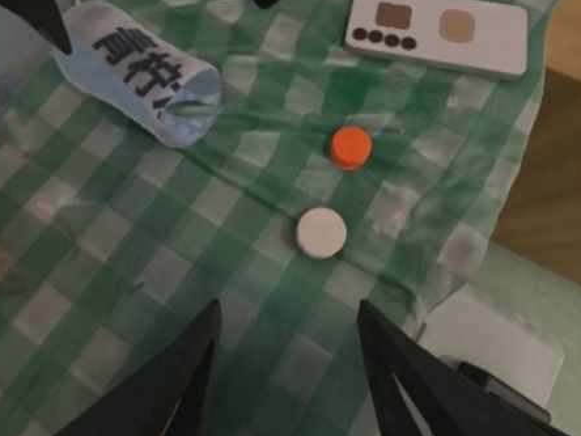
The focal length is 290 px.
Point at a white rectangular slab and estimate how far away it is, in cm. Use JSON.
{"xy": [484, 43], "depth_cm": 26.5}
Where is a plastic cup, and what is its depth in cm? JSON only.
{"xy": [149, 83], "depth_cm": 19.5}
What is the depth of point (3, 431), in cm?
20.1
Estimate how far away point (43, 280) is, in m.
0.228
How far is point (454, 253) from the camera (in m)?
0.223
